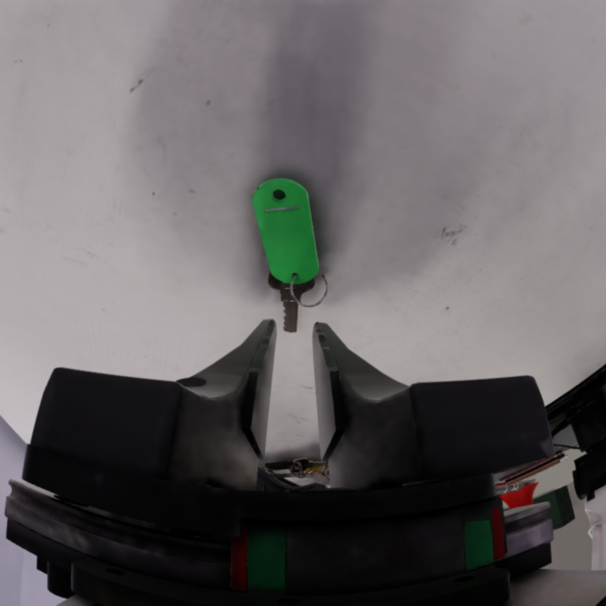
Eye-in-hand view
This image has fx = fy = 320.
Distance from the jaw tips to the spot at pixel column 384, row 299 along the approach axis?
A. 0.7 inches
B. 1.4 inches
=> A
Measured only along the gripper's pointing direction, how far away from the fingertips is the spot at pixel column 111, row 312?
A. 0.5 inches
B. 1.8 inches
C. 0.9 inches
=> A
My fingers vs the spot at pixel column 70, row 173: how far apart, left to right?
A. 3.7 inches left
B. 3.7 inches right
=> A
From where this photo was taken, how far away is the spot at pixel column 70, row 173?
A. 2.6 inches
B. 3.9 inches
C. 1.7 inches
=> B
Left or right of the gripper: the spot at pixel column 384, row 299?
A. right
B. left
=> A
